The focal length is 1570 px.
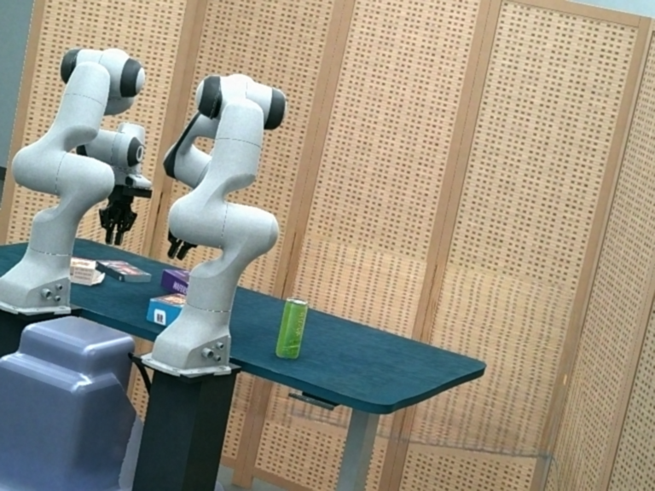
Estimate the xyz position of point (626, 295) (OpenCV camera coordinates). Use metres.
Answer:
(0.769, 0.128, 4.047)

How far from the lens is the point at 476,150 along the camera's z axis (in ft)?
15.034

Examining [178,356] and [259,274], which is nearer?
[178,356]

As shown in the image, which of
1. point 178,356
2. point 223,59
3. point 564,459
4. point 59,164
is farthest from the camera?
point 223,59

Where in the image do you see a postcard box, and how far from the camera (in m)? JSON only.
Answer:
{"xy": [124, 275], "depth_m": 4.384}

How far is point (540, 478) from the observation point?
448.5cm

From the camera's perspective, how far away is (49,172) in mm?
3849

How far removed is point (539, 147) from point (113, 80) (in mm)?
1239

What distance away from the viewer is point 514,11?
4493mm

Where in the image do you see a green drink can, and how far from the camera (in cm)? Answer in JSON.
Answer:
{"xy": [293, 313], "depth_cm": 389.9}

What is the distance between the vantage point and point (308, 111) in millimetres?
4872

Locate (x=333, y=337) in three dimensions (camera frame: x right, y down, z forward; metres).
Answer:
(0.015, 0.249, 4.235)

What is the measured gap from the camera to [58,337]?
11.881ft

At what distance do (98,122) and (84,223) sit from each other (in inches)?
47.55

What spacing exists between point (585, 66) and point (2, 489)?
1.954 metres

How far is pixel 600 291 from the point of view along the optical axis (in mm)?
4268

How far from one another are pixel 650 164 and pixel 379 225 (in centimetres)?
100.1

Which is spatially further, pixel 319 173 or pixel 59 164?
pixel 319 173

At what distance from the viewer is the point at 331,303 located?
4871 mm
